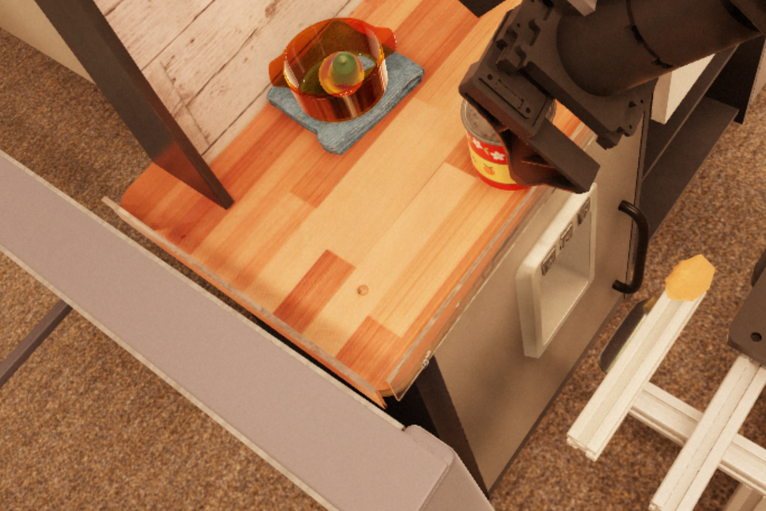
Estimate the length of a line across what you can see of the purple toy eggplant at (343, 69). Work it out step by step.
Physical size ≈ 3.7 cm
Edge pixels: (319, 79), (361, 62)
Size in pixels = sqrt((361 - 319)^2 + (79 - 62)^2) = 45 px
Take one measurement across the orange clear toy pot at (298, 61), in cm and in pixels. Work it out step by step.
Physical size ≈ 8.7 cm
Edge pixels: (300, 107), (376, 27)
Size in pixels = sqrt((376 - 300)^2 + (107 - 27)^2) = 110 px
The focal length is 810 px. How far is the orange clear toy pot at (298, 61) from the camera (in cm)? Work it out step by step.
Depth = focal length * physical size / size in pixels = 810 * 8.7 / 110 = 64.1 cm
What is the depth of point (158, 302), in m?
0.305
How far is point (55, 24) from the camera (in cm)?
54.2
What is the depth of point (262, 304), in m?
0.583
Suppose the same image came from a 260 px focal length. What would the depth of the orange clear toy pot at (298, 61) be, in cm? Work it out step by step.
Depth = focal length * physical size / size in pixels = 260 * 8.7 / 110 = 20.6 cm
